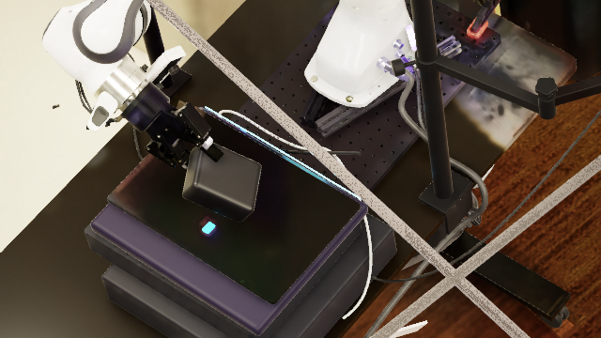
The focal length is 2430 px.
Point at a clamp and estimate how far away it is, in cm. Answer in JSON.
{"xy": [491, 5], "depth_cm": 443.6}
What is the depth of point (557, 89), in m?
3.789
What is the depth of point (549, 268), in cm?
509.5
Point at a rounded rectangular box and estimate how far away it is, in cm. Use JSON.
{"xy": [205, 180], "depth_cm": 395.3}
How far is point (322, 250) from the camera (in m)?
4.008
